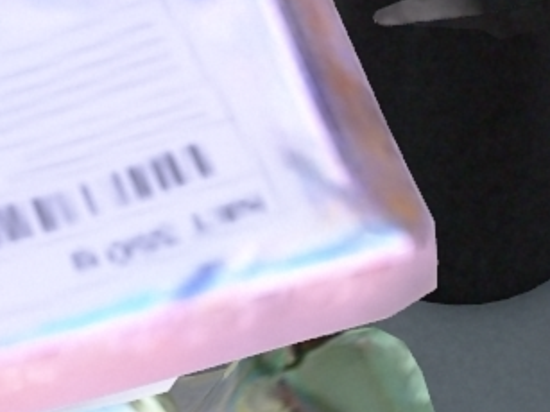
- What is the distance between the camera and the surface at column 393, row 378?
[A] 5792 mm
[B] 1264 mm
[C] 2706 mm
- [B] 1264 mm
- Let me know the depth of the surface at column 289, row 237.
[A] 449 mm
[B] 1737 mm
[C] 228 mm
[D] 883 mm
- [D] 883 mm
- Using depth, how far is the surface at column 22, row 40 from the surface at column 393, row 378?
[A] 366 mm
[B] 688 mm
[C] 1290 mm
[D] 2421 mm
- [A] 366 mm
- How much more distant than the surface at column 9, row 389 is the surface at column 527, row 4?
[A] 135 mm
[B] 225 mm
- [A] 135 mm
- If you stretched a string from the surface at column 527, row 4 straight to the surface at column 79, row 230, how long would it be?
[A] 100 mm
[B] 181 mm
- [B] 181 mm
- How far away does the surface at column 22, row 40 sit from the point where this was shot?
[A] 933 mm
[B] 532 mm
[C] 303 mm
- [A] 933 mm
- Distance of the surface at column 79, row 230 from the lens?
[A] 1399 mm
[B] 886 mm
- [B] 886 mm
